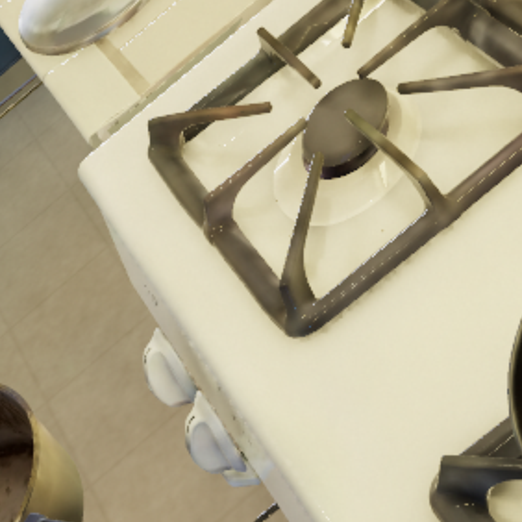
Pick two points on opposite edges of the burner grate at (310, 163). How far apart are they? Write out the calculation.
Physical size ≈ 22.9 cm
Endpoints: (212, 245), (489, 14)
Size in the image = sqrt((489 - 212)^2 + (245 - 14)^2) = 361 px
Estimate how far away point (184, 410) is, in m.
2.229
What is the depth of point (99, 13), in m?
1.189
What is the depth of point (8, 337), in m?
2.591
